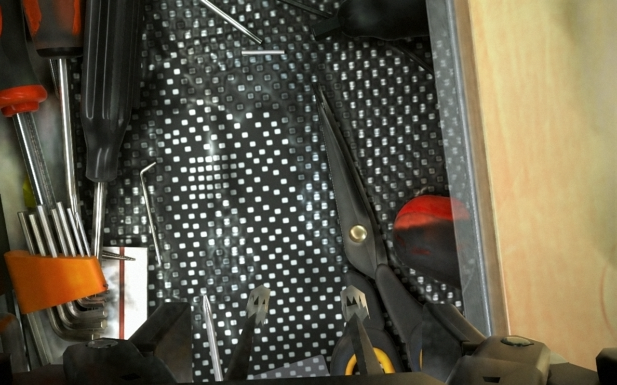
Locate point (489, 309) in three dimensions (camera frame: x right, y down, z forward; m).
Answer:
(0.061, 0.040, 0.238)

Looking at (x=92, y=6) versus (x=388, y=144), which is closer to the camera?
(x=92, y=6)

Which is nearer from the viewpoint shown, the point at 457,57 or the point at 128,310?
the point at 457,57

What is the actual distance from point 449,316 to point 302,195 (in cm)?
19.8

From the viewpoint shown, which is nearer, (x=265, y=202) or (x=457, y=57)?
(x=457, y=57)

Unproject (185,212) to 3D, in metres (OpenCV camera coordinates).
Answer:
(-0.060, 0.010, 0.341)

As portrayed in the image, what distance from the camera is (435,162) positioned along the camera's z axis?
1.107 ft

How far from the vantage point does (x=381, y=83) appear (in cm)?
33.4

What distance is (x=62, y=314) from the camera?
33.4 centimetres

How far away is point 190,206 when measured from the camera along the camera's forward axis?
34.1cm

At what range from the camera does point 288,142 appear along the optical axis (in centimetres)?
33.7

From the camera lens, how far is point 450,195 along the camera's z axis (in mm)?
270

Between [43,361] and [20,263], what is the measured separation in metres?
0.051

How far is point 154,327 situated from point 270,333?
214 mm

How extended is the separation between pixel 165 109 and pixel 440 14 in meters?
0.150

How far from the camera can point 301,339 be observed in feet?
1.134

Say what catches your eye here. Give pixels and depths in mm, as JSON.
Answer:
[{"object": "thin metal rod", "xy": [153, 227], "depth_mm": 339}]

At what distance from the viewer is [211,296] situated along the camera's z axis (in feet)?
1.130
